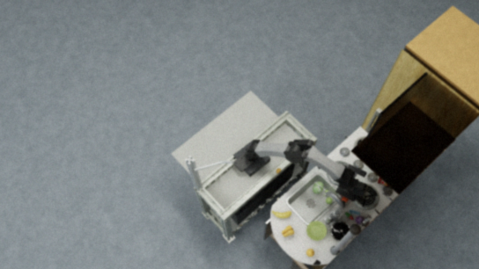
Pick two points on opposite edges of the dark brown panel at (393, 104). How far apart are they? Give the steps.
True size ≈ 31.6 cm
Edges: (365, 130), (427, 74)
Size in pixels = sqrt((427 - 365)^2 + (130 - 74)^2) = 84 px
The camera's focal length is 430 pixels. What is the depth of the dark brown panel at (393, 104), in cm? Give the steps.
Distance from the camera = focal length * true size / size in pixels = 430 * 31.6 / 84 = 161.8 cm
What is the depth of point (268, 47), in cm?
315.2
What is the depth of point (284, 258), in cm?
259.5
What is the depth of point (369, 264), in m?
2.585
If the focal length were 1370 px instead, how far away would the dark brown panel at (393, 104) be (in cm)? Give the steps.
Distance from the camera = focal length * true size / size in pixels = 1370 * 31.6 / 84 = 515.4 cm
